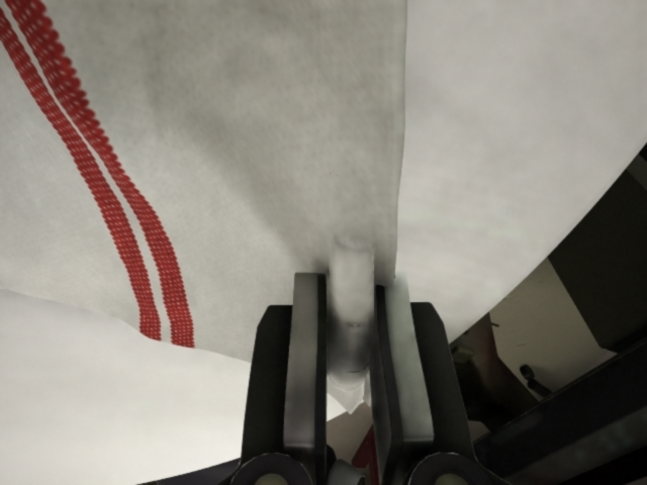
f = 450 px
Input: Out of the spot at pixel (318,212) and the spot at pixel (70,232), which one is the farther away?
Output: The spot at pixel (70,232)
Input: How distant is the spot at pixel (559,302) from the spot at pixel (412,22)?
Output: 1542 millimeters
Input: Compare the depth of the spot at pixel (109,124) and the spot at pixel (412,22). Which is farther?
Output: The spot at pixel (412,22)
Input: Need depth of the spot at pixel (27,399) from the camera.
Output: 285 millimeters
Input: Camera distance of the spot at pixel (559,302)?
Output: 1464 millimeters
